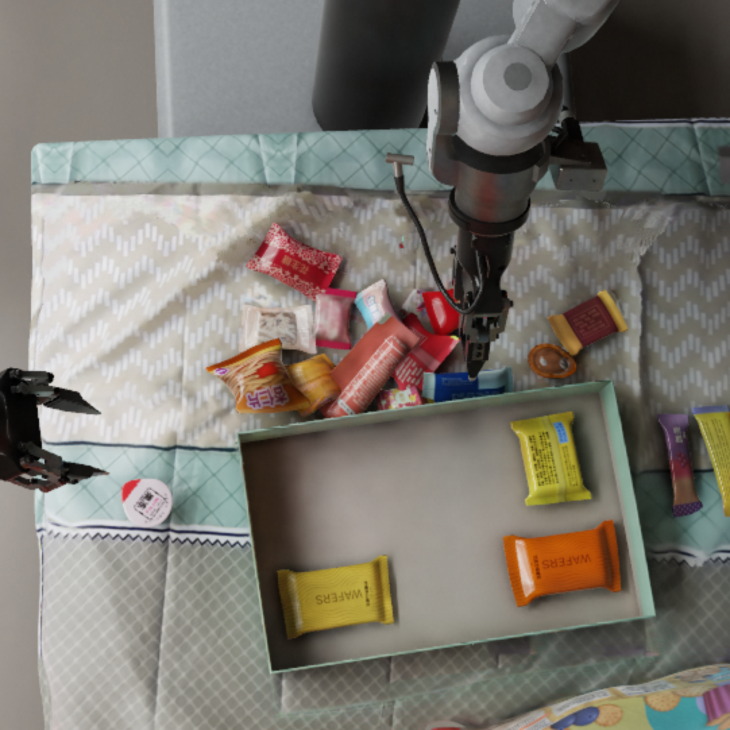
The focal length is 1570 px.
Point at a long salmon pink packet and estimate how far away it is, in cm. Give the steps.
Position in the image: (356, 377)
Edge pixels: (345, 356), (383, 386)
Span in pixels = sqrt((383 - 345)**2 + (386 - 356)**2) = 48 px
Real span ~ 4.6 cm
Depth = focal length * real span / span in pixels = 1570 * 4.6 / 48 = 150.5 cm
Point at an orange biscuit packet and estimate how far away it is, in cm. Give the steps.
Position in the image: (571, 553)
Edge pixels: (508, 572), (617, 555)
Span in pixels = sqrt((617 - 508)**2 + (572 - 555)**2) = 110 px
Real span ~ 10.5 cm
Depth = focal length * real span / span in pixels = 1570 * 10.5 / 110 = 149.9 cm
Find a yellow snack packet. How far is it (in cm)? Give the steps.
Position in the image: (536, 436)
Edge pixels: (542, 417), (559, 501)
Span in pixels = sqrt((559 - 542)**2 + (501 - 417)**2) = 86 px
Real span ~ 8.2 cm
Depth = focal length * real span / span in pixels = 1570 * 8.2 / 86 = 149.7 cm
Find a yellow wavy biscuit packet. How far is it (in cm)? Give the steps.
Position in the image: (333, 594)
Edge pixels: (282, 604), (389, 589)
Span in pixels = sqrt((389 - 282)**2 + (604 - 589)**2) = 108 px
Real span ~ 10.2 cm
Depth = focal length * real span / span in pixels = 1570 * 10.2 / 108 = 148.3 cm
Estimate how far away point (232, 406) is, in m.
1.502
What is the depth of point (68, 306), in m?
1.521
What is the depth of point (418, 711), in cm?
145.6
